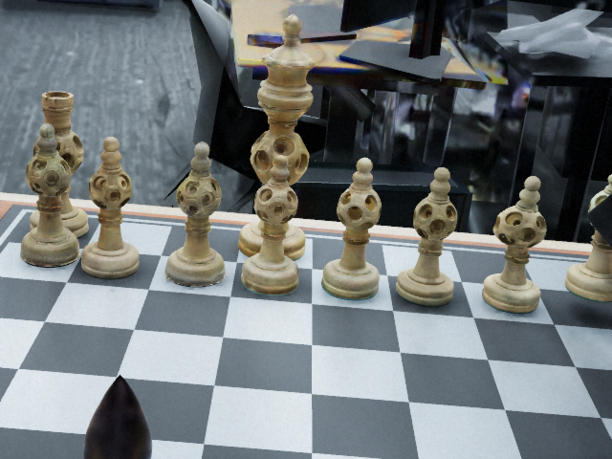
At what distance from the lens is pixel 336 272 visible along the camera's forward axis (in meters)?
0.454

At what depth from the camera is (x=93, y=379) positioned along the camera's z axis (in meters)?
0.368

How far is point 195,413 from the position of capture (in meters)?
0.353

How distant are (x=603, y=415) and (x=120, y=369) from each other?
19.9 cm

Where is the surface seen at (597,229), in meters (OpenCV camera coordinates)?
(0.137, 0.000, 0.435)

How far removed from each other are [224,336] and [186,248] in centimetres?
6.2

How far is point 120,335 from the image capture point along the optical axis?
402 millimetres

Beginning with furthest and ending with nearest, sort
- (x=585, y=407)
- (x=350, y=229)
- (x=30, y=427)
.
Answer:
(x=350, y=229) → (x=585, y=407) → (x=30, y=427)

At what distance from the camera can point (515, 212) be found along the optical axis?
444 mm

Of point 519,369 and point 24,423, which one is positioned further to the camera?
point 519,369

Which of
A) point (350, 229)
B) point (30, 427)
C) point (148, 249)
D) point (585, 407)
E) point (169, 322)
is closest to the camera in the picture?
point (30, 427)

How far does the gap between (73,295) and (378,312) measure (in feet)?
0.475

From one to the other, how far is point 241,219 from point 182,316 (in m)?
0.174

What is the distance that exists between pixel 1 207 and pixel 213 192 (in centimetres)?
15.6

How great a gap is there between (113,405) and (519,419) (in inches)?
8.36

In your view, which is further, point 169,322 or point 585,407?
point 169,322

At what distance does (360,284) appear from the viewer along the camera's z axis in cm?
44.9

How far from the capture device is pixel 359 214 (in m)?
0.442

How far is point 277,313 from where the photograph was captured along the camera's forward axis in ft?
1.425

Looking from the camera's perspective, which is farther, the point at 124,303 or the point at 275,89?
the point at 275,89

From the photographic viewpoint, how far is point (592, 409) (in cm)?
38.2

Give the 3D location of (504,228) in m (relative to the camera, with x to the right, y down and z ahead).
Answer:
(0.096, -0.001, 0.445)

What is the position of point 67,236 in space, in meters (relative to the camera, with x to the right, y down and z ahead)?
(-0.119, 0.004, 0.461)
